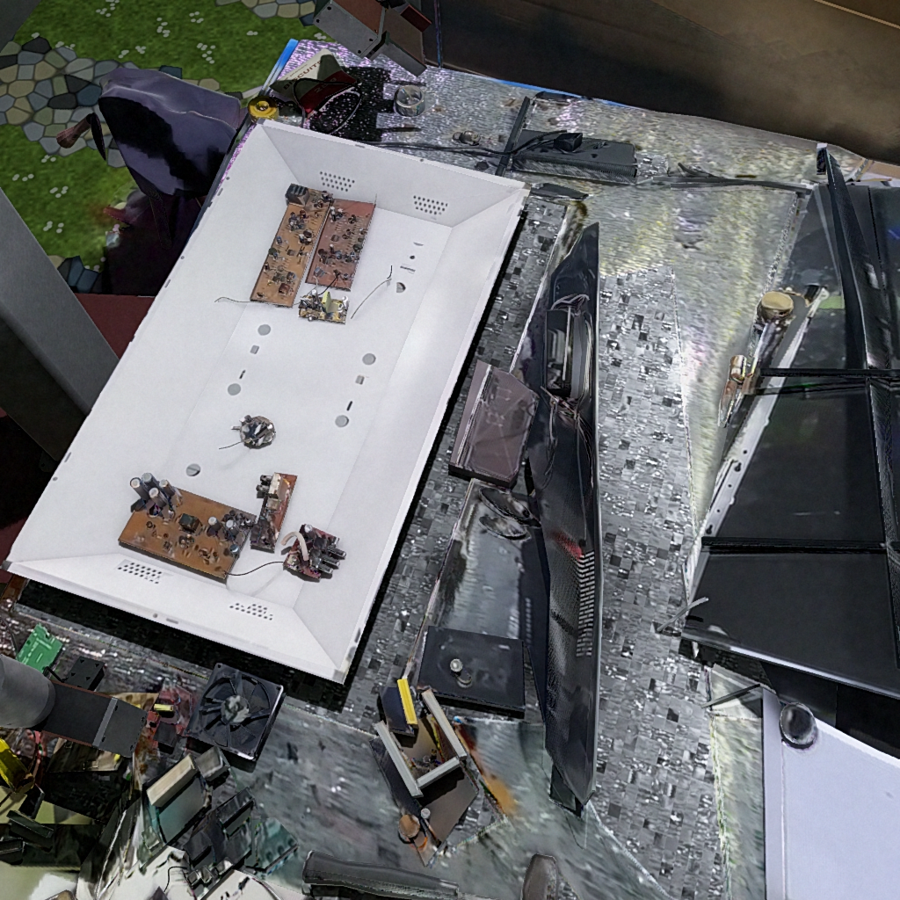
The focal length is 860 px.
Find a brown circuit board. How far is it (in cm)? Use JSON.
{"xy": [160, 520], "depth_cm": 103.6}
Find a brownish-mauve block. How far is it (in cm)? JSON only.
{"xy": [500, 440], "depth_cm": 106.4}
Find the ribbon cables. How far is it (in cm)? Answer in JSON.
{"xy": [98, 873], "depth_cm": 87.7}
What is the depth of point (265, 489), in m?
1.044
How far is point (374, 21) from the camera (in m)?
1.152
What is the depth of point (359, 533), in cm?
101.0
